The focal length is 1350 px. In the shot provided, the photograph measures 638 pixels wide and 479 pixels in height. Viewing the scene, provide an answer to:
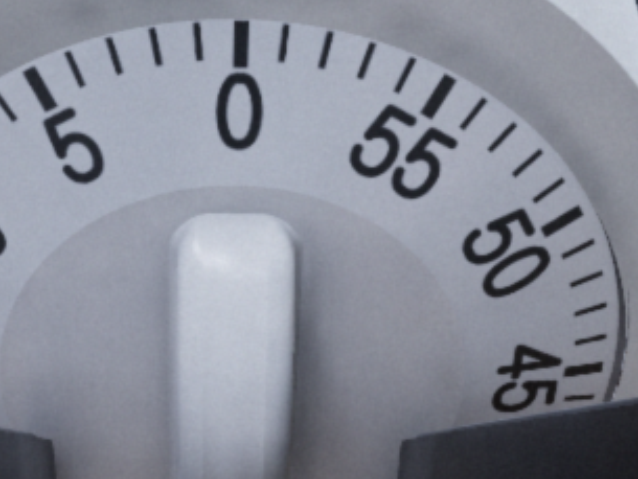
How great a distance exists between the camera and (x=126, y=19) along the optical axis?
0.093 metres

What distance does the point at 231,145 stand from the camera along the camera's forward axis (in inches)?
3.80

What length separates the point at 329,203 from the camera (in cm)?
9.9

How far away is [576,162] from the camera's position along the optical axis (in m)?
0.102

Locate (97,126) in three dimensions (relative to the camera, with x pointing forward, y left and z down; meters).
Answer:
(0.096, 0.016, -0.008)

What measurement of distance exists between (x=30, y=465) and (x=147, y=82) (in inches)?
1.14

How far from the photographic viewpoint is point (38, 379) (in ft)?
0.349

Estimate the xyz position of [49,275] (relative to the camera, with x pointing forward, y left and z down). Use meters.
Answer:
(0.101, 0.020, 0.003)

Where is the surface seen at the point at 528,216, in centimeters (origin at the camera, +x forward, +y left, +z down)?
(10.3, -1.6, -0.2)

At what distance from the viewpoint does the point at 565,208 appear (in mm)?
103

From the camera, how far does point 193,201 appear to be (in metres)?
0.098

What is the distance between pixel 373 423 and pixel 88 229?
29 mm

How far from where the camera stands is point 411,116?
0.097 meters

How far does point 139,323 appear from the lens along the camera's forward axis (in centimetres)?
10.3
